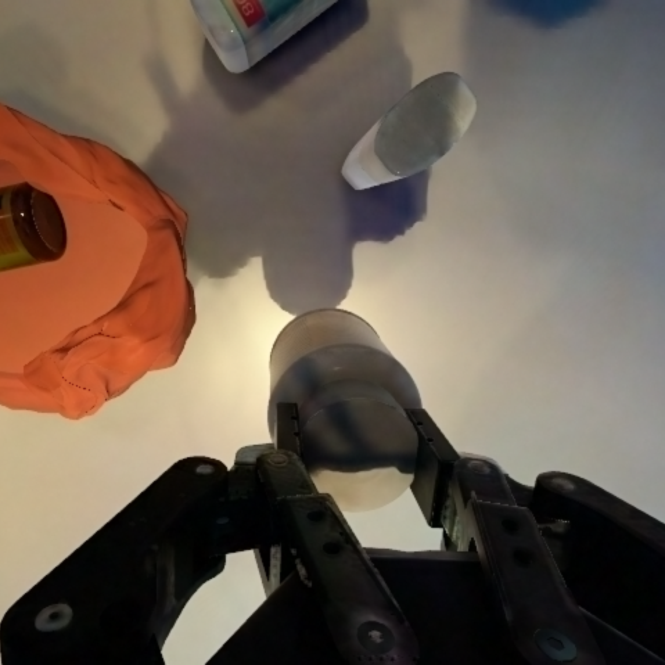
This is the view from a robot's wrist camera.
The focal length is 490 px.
**How far apart are the jaw tips and the white capped bottle at pixel column 322, row 337?**
3.7 centimetres.

**Along the line the hand is pointing, how far ahead of the fingertips does the white deodorant stick at pixel column 363, row 179 lie?**
12.6 centimetres.

**How much left-right adjustment before the fingers are lined up with the white deodorant stick at pixel column 363, row 179?**
Right 2.4 centimetres.

**Per the end effector's camera, does it need to go up or down to point at the white deodorant stick at pixel column 363, row 179?**
Up.

